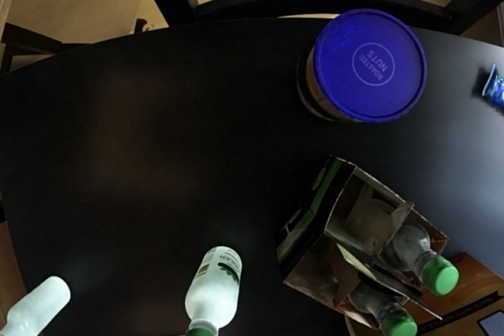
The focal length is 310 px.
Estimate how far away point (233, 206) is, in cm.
34.5
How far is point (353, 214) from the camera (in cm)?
33.6
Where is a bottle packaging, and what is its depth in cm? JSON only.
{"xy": [318, 255], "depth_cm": 35.3}
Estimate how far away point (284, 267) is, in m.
0.262
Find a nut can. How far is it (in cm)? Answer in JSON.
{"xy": [380, 86], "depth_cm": 20.1}
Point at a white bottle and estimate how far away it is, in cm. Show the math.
Position in the image: (224, 267)
Opposite edges: (191, 284), (237, 300)
Size in the image = √((237 − 191)² + (300 − 284)²) = 49 px
True size ≈ 4.5 cm
Distance = focal length × true size ÷ size in the image = 310 × 4.5 ÷ 49 = 28.5 cm
